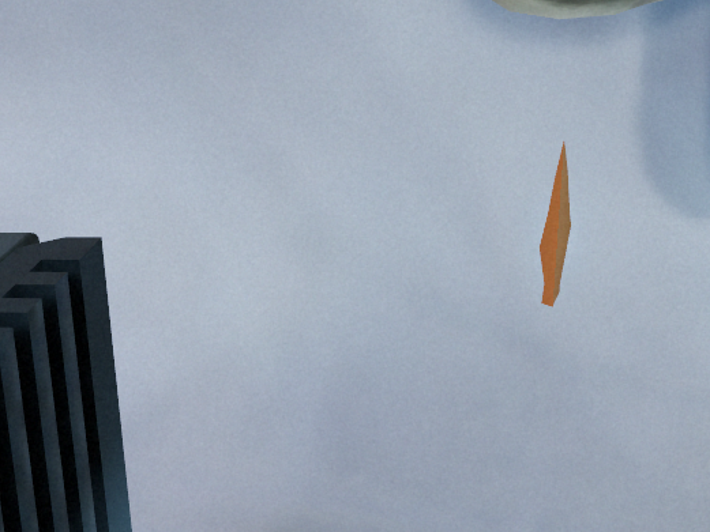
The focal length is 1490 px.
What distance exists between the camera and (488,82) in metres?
0.190

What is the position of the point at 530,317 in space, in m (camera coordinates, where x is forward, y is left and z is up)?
(0.200, -0.024, -0.007)

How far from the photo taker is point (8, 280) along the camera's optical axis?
0.077m

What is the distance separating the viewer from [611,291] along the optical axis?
0.654 feet

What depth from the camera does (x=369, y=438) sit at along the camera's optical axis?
208 millimetres

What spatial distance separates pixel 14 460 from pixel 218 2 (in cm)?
12.9

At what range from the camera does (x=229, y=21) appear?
19.3 centimetres

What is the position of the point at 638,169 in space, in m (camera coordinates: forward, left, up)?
(0.194, -0.037, 0.013)

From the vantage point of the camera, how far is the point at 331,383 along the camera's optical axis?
0.678 feet

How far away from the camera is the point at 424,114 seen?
0.633 feet

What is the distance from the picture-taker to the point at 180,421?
212mm

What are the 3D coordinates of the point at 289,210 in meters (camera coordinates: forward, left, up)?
(0.200, 0.009, 0.007)

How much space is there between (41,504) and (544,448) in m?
0.138

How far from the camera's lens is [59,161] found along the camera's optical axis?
0.203 m
